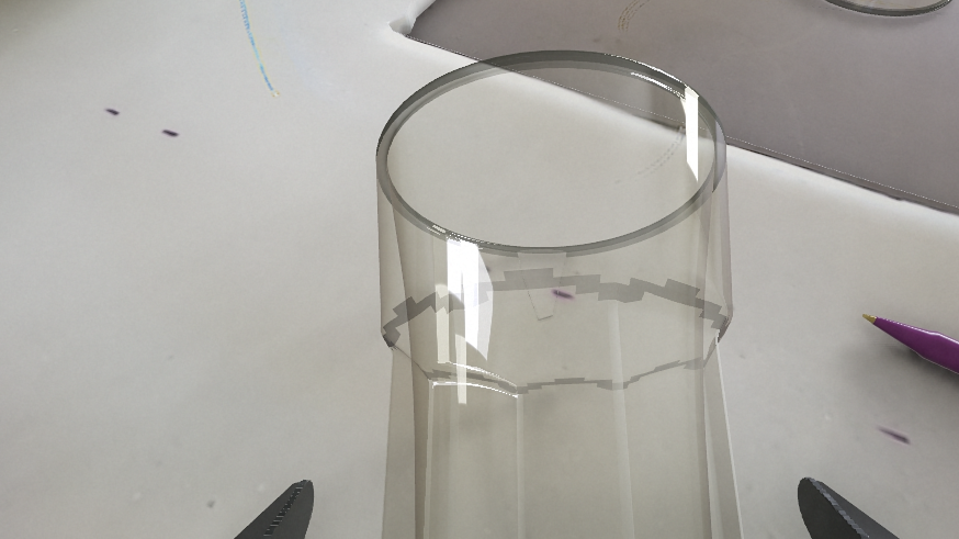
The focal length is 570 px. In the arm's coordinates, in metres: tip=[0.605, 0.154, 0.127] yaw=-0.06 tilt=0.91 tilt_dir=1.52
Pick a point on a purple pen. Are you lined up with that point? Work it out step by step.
Purple pen: at (946, 352)
Where the gripper would land if lowered vertically: (545, 502)
Gap right in the picture ≈ 0.112 m
Gap up in the picture ≈ 0.038 m
Picture right, in the arm's axes = (cos(yaw), sin(yaw)) = (cos(-0.06), sin(-0.06)) = (0.998, -0.060)
Picture up, in the arm's axes = (-sin(yaw), cos(yaw)) = (0.060, 0.998)
Move = gap right × picture right + gap up × picture up = 0.112 × (0.998, -0.060) + 0.038 × (0.060, 0.998) = (0.114, 0.031) m
Target = tip + move = (0.605, 0.154) + (0.114, 0.031) = (0.719, 0.185) m
Distance to move = √(0.114² + 0.031²) = 0.118 m
Lined up (within 0.02 m)? 0.118 ≥ 0.02, so no
